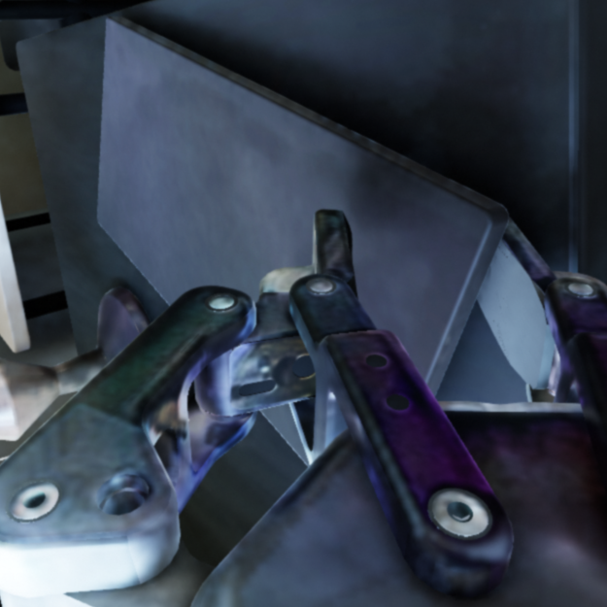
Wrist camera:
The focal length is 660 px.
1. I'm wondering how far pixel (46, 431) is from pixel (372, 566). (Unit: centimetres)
4.5cm
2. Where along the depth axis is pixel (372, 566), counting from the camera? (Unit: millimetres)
75mm
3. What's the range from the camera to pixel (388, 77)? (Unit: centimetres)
18.6cm
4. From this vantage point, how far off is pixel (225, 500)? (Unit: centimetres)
38.7cm
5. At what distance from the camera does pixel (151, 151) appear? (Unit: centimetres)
30.6cm
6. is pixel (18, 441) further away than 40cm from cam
yep
